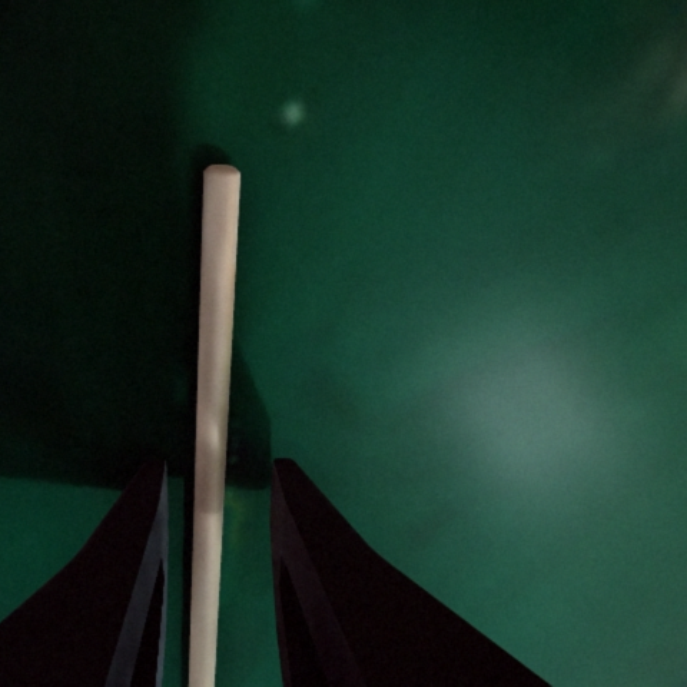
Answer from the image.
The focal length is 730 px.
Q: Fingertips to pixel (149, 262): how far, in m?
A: 0.038 meters
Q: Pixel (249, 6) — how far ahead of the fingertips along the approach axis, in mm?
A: 11 millimeters
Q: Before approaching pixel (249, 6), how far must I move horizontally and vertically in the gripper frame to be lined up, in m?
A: right: 0.005 meters and up: 0.069 meters
